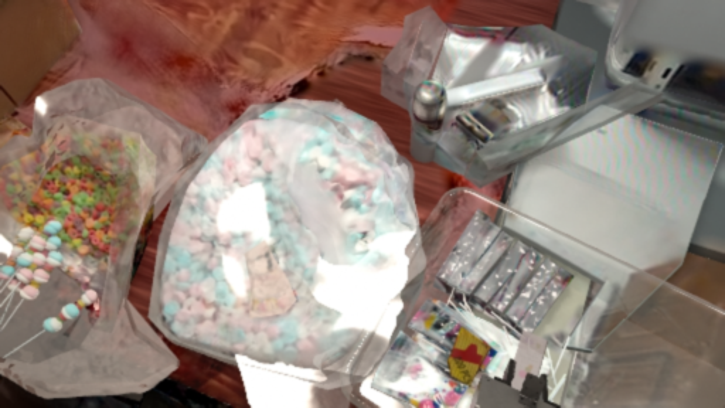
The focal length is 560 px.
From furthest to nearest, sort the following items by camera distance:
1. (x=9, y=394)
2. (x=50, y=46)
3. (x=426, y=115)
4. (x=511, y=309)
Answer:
(x=50, y=46), (x=9, y=394), (x=426, y=115), (x=511, y=309)

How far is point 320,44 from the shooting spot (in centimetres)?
139.8

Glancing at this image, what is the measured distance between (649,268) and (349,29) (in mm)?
882

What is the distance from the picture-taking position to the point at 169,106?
1312mm

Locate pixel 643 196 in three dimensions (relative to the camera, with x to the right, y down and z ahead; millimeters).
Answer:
(578, -16, 1157)

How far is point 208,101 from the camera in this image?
1.318m

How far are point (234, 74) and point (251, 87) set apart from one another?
0.197 ft

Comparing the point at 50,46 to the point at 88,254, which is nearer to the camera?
the point at 88,254

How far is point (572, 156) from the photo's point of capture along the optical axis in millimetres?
1205

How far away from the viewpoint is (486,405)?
2.560ft

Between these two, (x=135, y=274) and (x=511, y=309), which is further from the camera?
(x=135, y=274)

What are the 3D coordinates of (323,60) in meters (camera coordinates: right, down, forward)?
(-0.095, -0.351, 1.374)

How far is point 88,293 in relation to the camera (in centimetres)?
106.4

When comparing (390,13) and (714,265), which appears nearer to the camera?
(714,265)

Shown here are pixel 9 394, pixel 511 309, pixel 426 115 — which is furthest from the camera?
pixel 9 394

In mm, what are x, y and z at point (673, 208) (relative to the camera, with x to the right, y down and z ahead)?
(631, 10, 1143)

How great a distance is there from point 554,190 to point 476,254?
252mm

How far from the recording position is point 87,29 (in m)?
1.436

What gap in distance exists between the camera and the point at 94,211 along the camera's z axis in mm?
1115

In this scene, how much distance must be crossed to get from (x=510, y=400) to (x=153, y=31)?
3.950 feet

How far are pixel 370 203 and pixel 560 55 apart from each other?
0.595 m

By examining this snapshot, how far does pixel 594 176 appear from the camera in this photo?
1180mm

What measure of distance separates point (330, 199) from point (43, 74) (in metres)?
0.831
